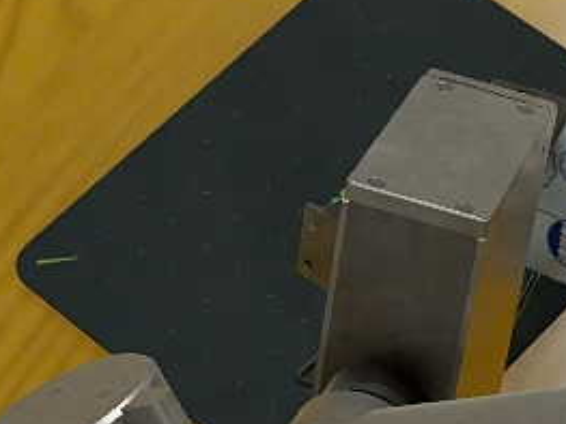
**How far does the camera sit from the point at column 106, row 218 (centimetres)? Answer in JSON.**
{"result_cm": 106.9}

**Okay, the point at column 50, row 328 versus the point at column 554, row 143: which one's closer to the camera? Answer in JSON.**
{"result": "point at column 554, row 143"}

**Range to the point at column 52, row 418 (centimetres)? Answer in JSON.**
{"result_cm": 58.2}

